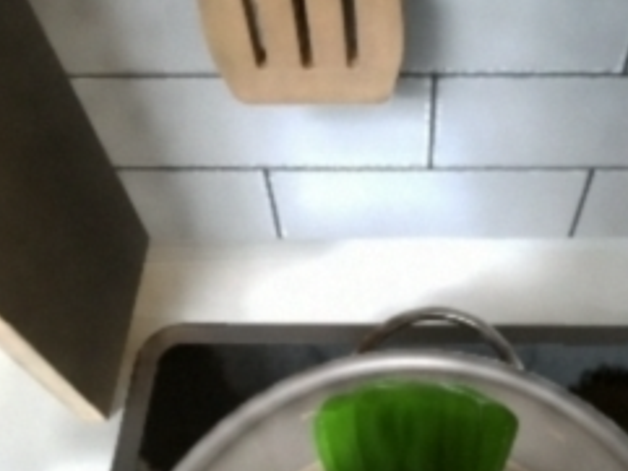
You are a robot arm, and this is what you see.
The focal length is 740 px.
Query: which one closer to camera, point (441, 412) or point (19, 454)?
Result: point (441, 412)
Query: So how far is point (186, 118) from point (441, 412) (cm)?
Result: 13.8 cm
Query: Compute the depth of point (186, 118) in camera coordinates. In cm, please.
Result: 21.3 cm
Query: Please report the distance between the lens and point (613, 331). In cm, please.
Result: 22.0 cm
